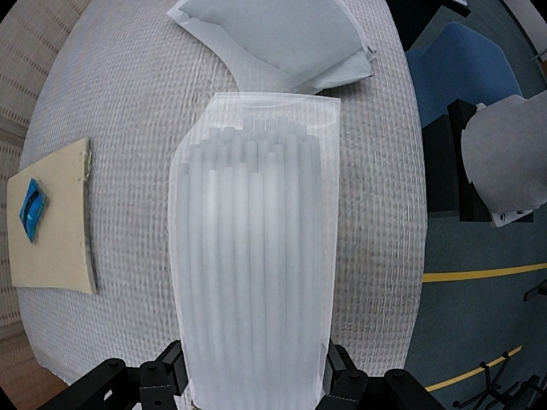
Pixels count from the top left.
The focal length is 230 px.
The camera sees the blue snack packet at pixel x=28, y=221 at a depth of 0.201 m.
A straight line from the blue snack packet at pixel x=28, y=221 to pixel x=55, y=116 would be 0.189 m long.
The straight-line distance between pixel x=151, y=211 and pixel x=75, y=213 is 0.125 m.
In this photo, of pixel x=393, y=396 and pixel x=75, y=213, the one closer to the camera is pixel x=393, y=396.
